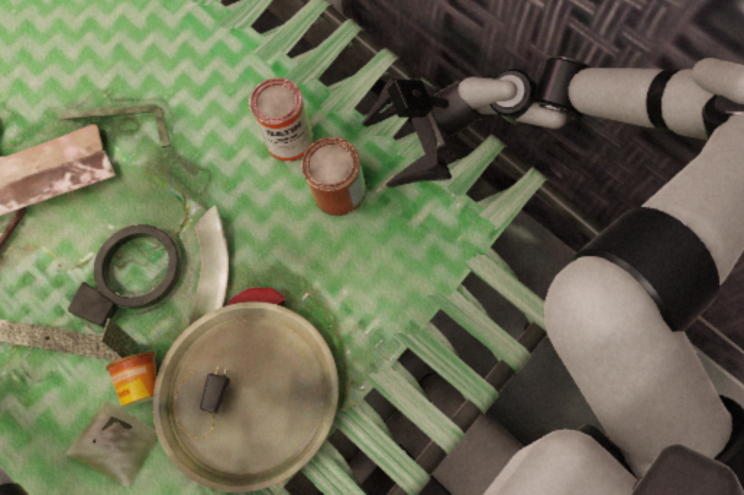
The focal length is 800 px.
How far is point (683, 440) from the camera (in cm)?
52.8
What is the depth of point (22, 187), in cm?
108.6
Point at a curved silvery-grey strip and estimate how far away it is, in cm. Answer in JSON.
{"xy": [212, 285], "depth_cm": 105.4}
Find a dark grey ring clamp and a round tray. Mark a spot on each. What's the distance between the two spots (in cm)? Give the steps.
Dark grey ring clamp: pixel (87, 301), depth ≈ 102.4 cm
Round tray: pixel (264, 362), depth ≈ 100.1 cm
Offset across the image ≈ 24.1 cm
Depth offset = 102.4 - 100.1 = 2.3 cm
Total distance = √(offset across the image² + depth offset²) = √(24.1² + 2.3²) = 24.2 cm
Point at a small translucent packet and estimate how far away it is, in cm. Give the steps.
Position in the image: (113, 432)
Edge pixels: (85, 427), (144, 460)
Size in pixels = √((144 - 85)² + (460 - 427)²) = 68 px
Real size ≈ 8.4 cm
Depth = focal length · real size / size in pixels = 800 · 8.4 / 68 = 98.8 cm
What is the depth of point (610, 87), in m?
0.855
